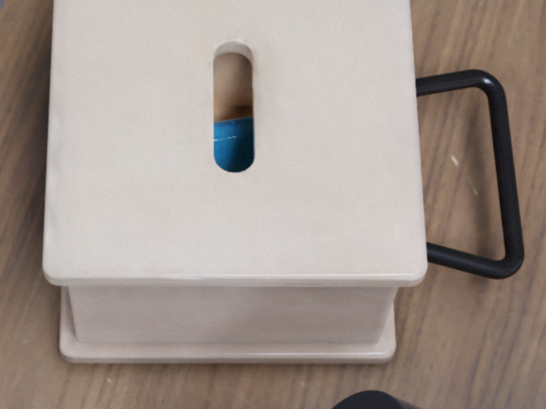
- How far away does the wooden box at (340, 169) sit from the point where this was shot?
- Approximately 644 millimetres.
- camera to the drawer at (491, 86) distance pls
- Approximately 735 millimetres.
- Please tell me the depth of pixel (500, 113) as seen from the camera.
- Approximately 729 millimetres.
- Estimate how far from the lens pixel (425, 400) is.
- Approximately 724 millimetres.
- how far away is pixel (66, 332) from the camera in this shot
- Approximately 716 millimetres.
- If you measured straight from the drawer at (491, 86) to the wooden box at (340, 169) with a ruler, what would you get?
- Approximately 123 millimetres.
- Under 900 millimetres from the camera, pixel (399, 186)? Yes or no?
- Yes.
